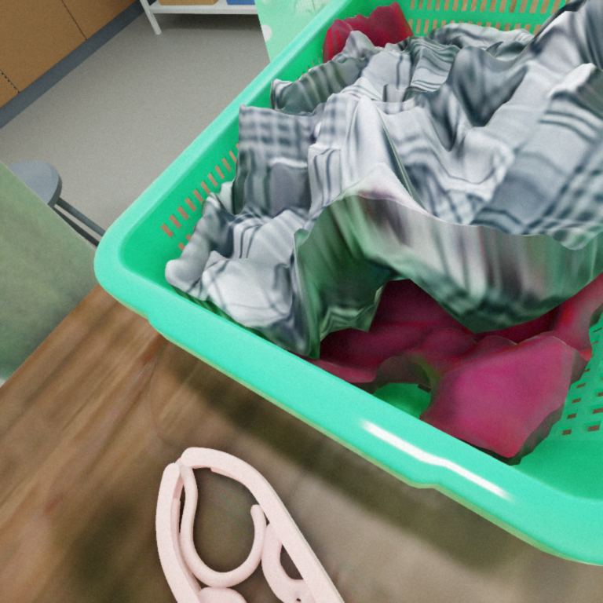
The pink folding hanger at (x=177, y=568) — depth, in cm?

Somewhere near 20.5 centimetres.

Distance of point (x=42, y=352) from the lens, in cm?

It's 31.9 centimetres away.

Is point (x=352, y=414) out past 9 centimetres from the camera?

yes

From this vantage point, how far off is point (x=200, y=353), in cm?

I'd estimate 15.8 centimetres.

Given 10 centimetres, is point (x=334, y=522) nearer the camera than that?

no

